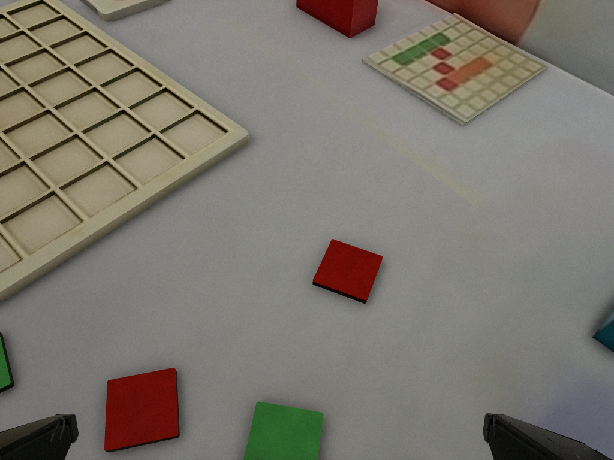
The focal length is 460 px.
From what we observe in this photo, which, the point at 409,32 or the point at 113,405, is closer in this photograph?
the point at 113,405

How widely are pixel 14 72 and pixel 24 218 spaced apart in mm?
122

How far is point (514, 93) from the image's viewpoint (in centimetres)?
28.8

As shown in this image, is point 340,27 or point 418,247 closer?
point 418,247

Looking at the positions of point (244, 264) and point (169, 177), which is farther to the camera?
point (169, 177)

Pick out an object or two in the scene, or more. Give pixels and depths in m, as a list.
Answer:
- small pattern card (453, 64): 0.301 m
- red tile (150, 411): 0.163 m

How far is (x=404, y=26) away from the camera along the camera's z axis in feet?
1.092

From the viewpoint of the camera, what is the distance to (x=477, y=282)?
0.668 feet

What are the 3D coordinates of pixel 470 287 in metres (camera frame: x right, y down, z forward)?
(0.072, 0.025, 0.202)

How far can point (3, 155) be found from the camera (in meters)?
0.236

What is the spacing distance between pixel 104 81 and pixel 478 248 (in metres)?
0.230

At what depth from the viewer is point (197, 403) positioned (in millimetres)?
168

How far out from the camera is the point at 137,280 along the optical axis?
198 millimetres

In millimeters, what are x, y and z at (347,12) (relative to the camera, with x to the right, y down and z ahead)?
(27, -147, 308)

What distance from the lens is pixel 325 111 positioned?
0.271m

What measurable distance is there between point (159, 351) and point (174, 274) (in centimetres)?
3.5

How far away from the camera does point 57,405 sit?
0.166m

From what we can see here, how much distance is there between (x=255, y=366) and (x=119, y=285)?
0.229 ft
